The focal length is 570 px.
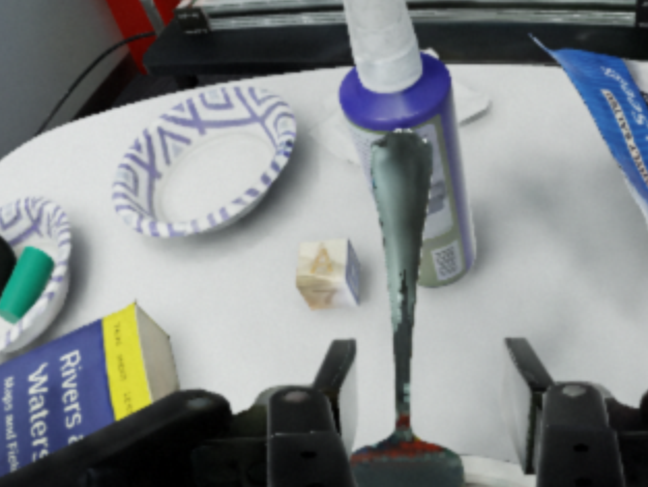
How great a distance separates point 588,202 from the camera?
332 mm

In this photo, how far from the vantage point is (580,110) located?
37.7 centimetres

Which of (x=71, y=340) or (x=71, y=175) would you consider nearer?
(x=71, y=340)

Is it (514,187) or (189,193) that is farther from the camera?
(189,193)

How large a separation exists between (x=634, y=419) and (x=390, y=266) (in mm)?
101

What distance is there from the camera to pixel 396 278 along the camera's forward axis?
185 millimetres

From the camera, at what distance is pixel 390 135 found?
168mm

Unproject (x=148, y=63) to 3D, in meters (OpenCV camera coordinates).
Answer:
(-0.196, -0.188, 0.577)

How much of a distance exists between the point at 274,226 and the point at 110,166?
19.7 cm

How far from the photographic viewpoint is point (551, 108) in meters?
0.387

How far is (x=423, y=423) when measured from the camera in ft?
0.941

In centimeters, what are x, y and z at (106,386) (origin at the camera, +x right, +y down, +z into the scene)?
(-12.3, 8.3, 30.1)

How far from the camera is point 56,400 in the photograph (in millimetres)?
304

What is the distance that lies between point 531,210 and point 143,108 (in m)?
0.383

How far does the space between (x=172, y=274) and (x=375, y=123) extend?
0.224 m

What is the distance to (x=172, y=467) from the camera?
0.107 meters
